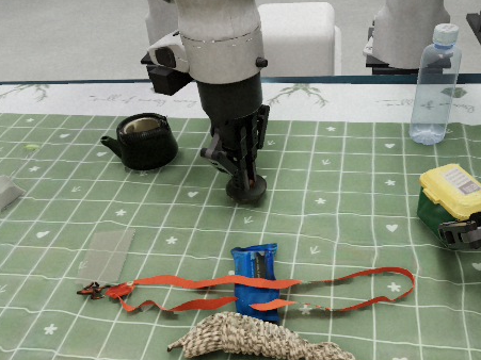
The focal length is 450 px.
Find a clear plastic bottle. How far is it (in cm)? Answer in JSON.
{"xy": [430, 92], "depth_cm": 65.9}
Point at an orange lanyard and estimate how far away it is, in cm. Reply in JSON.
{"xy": [150, 280], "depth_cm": 54.7}
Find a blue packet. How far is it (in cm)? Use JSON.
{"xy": [247, 261], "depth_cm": 53.2}
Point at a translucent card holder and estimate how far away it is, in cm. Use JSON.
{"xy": [97, 262], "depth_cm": 57.3}
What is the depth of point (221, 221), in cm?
62.2
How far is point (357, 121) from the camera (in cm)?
78.7
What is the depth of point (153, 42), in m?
1.007
